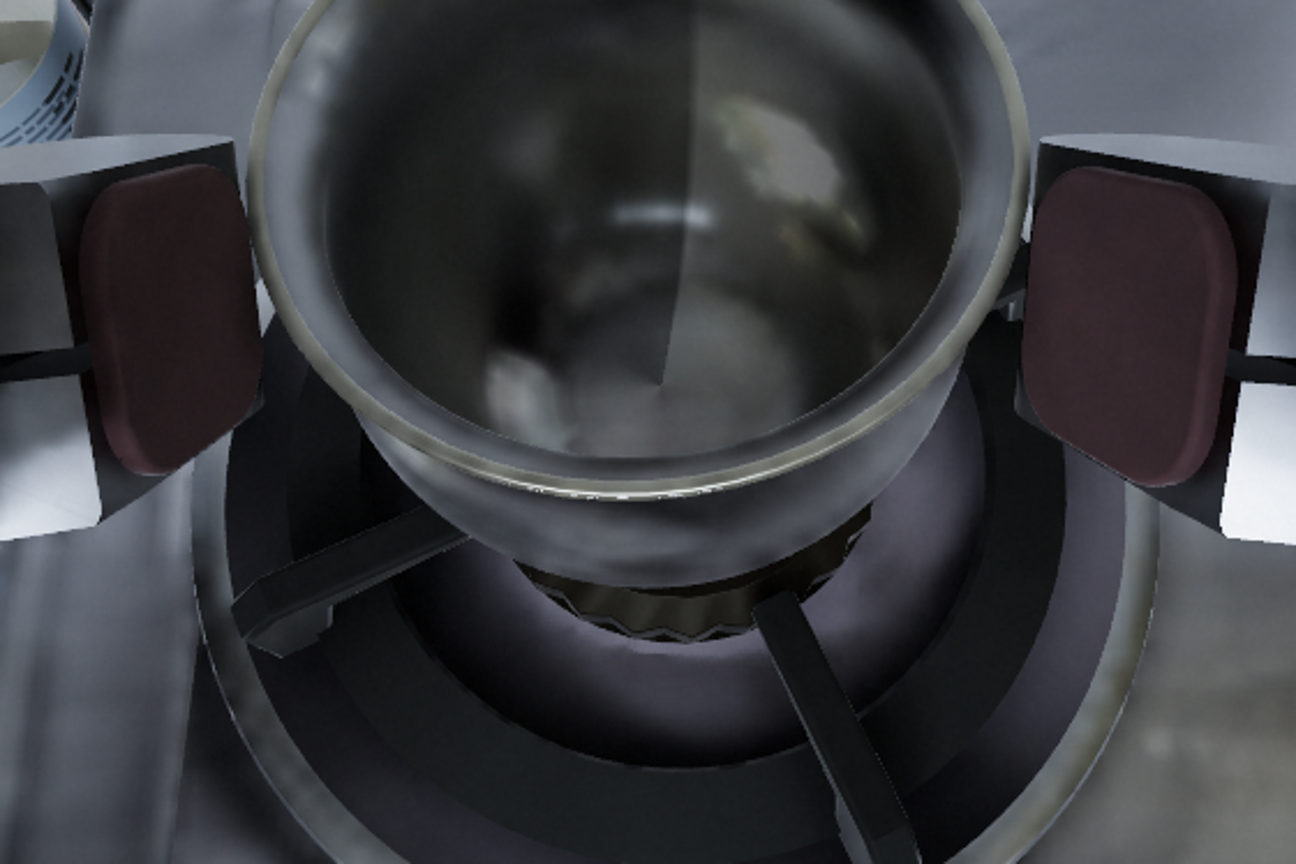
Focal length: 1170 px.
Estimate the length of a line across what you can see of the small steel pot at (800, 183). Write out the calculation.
Physical span ≈ 8.8 cm
Opposite edges: (257, 264), (1011, 264)
Span in pixels = 1011 - 257 = 754 px
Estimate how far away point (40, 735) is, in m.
0.24
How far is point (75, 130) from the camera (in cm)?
28.9
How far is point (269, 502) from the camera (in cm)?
25.7
